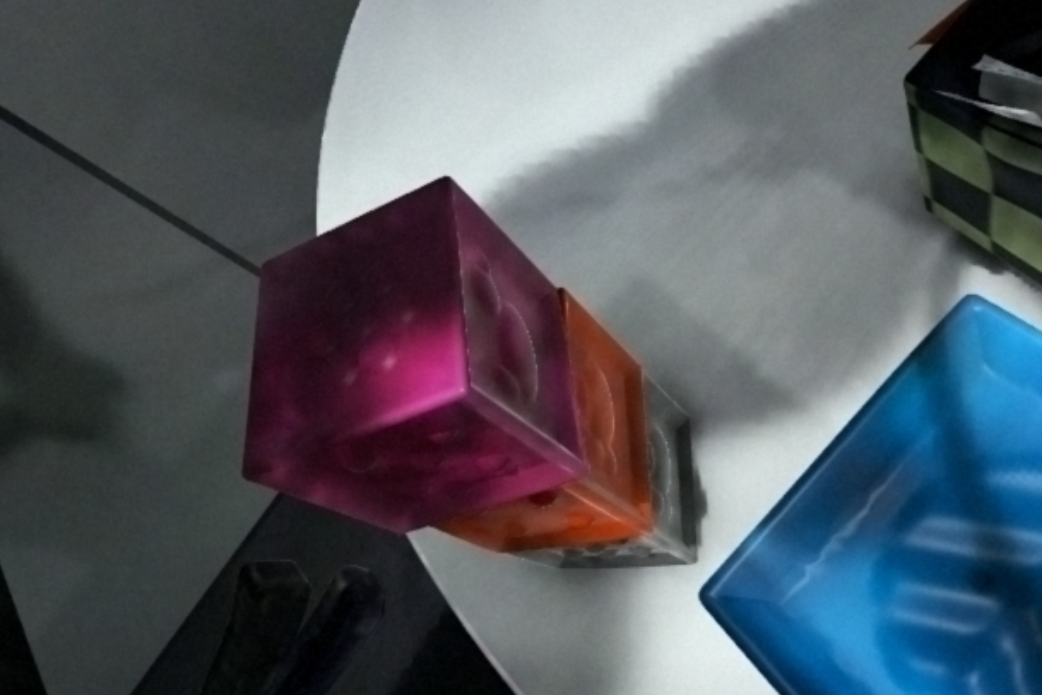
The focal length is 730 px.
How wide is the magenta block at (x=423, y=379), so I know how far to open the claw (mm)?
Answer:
77
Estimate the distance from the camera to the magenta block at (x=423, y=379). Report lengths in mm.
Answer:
139
